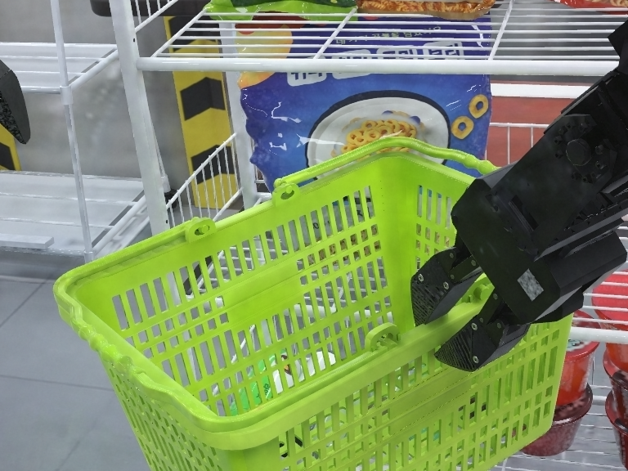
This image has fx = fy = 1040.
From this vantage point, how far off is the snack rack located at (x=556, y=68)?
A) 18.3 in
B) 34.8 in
B
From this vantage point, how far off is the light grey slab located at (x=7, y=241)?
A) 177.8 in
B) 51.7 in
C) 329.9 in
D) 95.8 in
D
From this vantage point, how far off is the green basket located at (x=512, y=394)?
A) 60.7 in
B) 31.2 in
B
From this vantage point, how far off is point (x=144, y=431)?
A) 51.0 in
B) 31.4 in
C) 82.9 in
B
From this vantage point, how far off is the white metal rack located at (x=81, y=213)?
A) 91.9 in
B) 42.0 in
A
